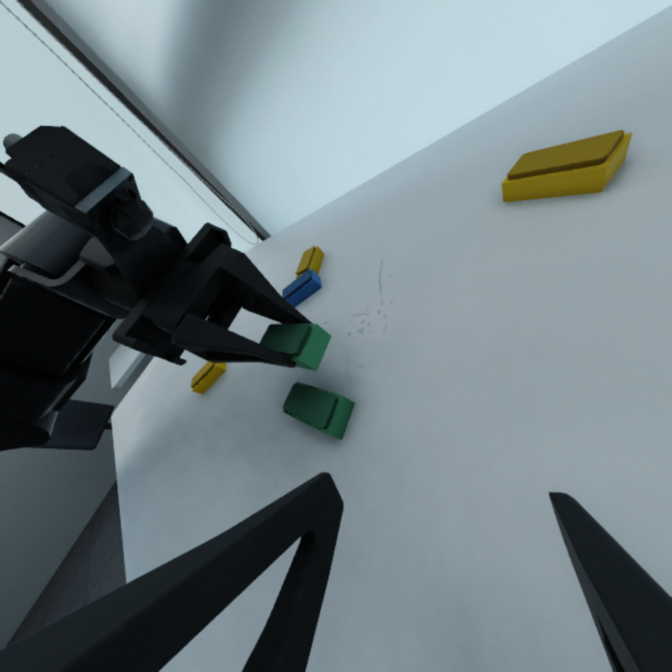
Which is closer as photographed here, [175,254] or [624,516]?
[624,516]

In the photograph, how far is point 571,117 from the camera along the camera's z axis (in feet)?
0.688

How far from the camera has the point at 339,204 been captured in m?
0.475

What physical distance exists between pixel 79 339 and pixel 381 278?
0.323 metres

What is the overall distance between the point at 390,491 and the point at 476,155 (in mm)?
378

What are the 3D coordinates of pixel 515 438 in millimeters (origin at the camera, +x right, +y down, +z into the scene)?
(97, 55, 116)

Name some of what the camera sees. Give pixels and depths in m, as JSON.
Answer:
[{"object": "blue brick", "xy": [311, 278], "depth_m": 0.319}, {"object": "yellow brick", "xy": [532, 168], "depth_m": 0.175}]

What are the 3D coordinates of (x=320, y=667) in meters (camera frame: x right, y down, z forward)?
(-0.008, 0.177, 0.115)

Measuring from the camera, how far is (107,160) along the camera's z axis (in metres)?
0.083

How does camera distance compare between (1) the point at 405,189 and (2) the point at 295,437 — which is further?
(1) the point at 405,189

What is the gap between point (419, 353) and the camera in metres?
0.176

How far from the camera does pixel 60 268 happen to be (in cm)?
14.0

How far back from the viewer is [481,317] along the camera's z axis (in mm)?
161

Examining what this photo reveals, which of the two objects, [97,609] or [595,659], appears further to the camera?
[595,659]

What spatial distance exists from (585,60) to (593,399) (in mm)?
395

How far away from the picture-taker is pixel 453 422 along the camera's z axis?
137 millimetres

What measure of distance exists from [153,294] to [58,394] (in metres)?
0.245

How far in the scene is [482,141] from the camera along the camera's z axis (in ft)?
0.910
